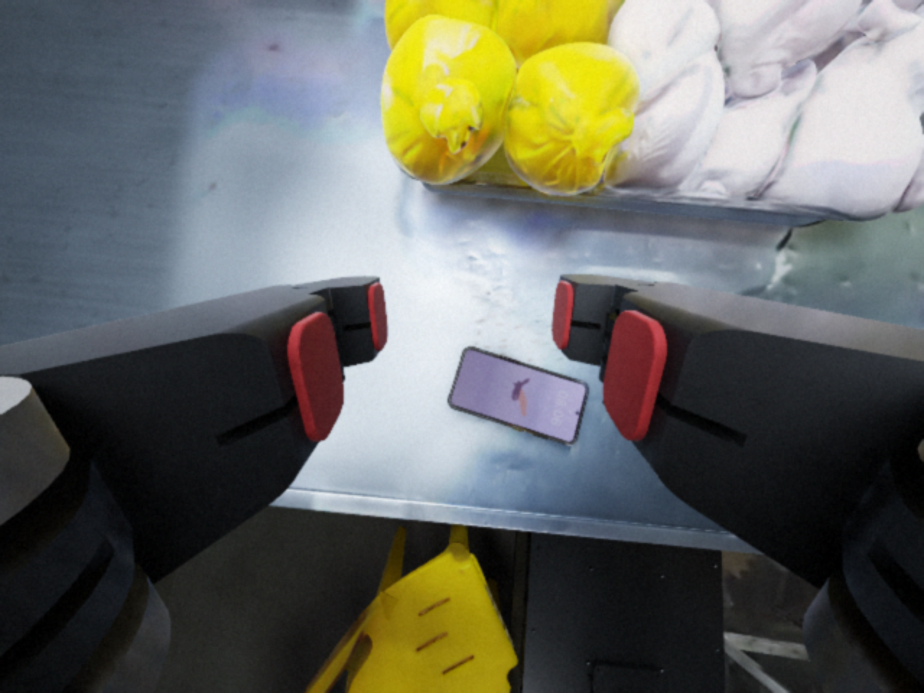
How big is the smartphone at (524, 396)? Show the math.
True span ≈ 16.6 cm
Edge pixels: (454, 375), (583, 415)
Span in pixels = √((583 − 454)² + (415 − 375)²) = 135 px
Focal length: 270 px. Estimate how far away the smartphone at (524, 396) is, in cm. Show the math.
Depth = focal length × true span / span in pixels = 270 × 16.6 / 135 = 33.2 cm
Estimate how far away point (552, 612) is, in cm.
71.7
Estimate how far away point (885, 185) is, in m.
0.280
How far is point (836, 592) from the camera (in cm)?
3.9
